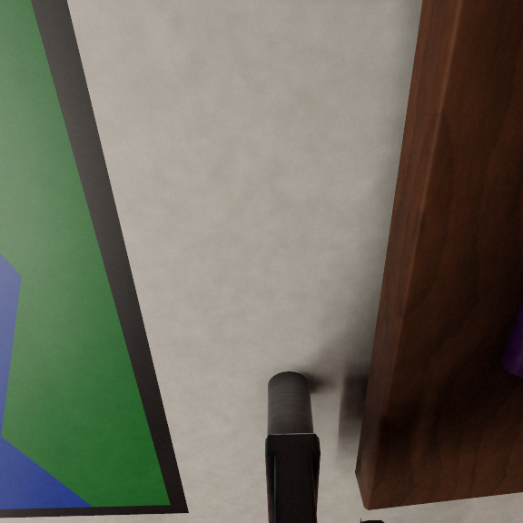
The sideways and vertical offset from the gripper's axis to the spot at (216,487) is 20 mm to the left and 41 mm down.
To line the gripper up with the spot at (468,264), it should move 35 mm to the right and 57 mm up.
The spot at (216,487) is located 72 mm from the end effector's fingertips.
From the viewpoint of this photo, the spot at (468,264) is 79 mm away.
